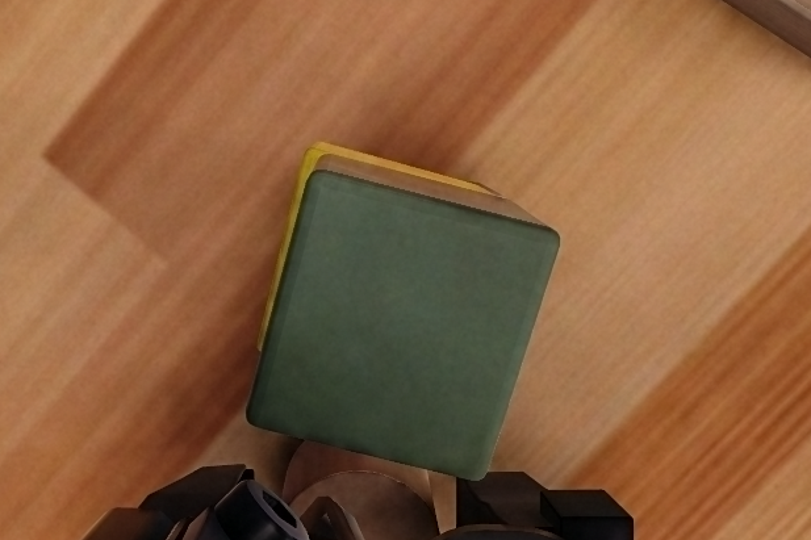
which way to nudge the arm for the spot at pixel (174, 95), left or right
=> Left, I think.
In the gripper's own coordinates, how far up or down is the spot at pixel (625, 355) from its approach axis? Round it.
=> Jog 3 cm up.
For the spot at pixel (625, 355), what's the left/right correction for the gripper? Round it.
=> From here, 5 cm to the right.
